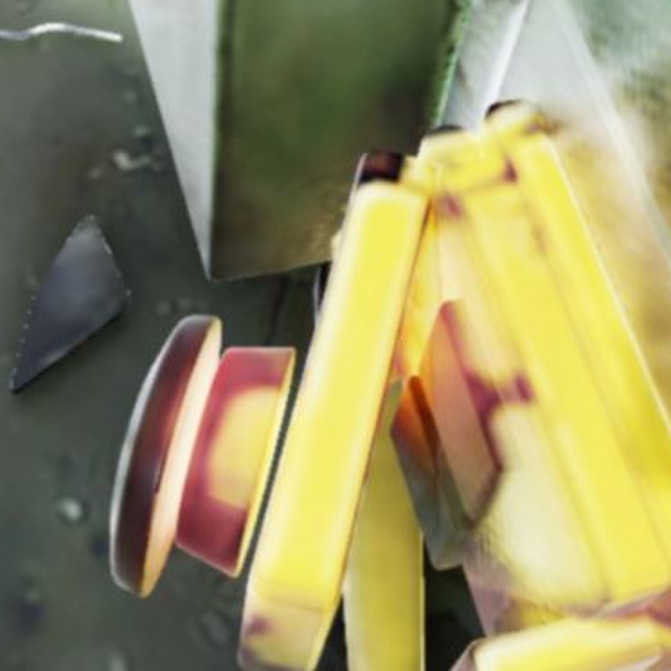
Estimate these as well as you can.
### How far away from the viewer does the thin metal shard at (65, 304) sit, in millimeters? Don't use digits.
two hundred sixty-two millimetres

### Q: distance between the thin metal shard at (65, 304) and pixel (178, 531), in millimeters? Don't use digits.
one hundred sixteen millimetres

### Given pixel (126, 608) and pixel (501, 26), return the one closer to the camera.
pixel (501, 26)

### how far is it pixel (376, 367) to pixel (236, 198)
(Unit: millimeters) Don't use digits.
seventy-nine millimetres

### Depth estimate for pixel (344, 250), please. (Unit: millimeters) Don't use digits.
one hundred fifty-five millimetres

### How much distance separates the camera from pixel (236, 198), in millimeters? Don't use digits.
two hundred nineteen millimetres

